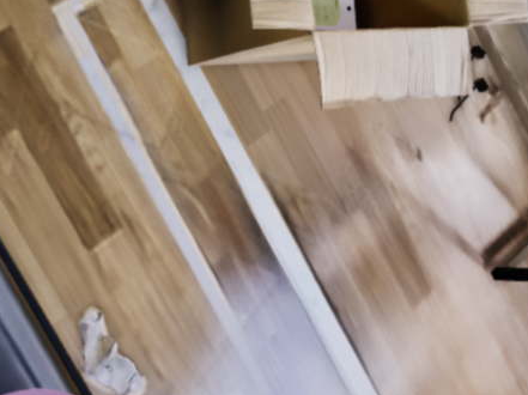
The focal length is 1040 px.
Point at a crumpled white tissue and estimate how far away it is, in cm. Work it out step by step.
Position in the image: (114, 371)
Edge pixels: (80, 319), (124, 393)
Apparent size = √((124 − 80)² + (393 − 319)²) = 86 px
Actual size ≈ 14.8 cm
Distance from the camera = focal length × actual size / apparent size = 1040 × 14.8 / 86 = 179.0 cm
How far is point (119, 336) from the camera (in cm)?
175.6
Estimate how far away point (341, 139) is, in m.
2.053
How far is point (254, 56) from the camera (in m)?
1.852
